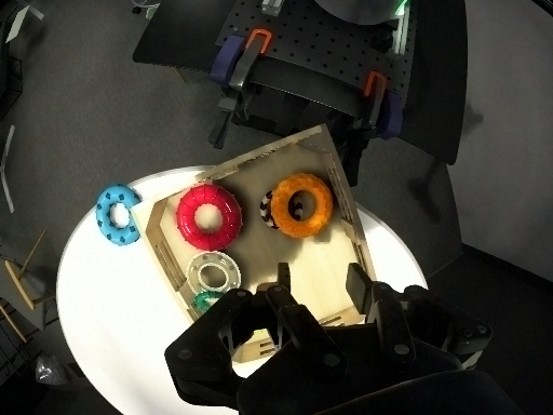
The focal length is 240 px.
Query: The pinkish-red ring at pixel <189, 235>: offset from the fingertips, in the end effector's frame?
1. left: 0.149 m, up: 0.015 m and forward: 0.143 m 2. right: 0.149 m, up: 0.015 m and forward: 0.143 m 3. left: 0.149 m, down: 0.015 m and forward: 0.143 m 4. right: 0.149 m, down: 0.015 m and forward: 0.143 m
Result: 3
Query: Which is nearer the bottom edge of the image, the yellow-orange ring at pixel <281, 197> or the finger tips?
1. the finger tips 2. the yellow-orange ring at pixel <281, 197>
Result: 1
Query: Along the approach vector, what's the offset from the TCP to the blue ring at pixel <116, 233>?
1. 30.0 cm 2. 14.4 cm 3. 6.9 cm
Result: 2
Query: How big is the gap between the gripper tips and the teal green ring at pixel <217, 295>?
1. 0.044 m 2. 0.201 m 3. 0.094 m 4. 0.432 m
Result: 2
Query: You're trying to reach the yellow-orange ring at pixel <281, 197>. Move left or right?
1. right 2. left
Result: 2
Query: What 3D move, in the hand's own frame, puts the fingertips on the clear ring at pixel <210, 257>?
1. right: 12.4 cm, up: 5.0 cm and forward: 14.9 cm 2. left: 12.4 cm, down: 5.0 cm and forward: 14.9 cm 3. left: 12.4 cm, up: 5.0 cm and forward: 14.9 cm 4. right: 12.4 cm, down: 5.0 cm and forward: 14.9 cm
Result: 2
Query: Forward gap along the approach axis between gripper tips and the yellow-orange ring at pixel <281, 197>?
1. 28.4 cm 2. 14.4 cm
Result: 2
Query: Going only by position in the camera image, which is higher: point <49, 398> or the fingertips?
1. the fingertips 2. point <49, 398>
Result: 1
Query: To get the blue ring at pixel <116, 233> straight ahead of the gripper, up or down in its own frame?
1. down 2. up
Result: 1
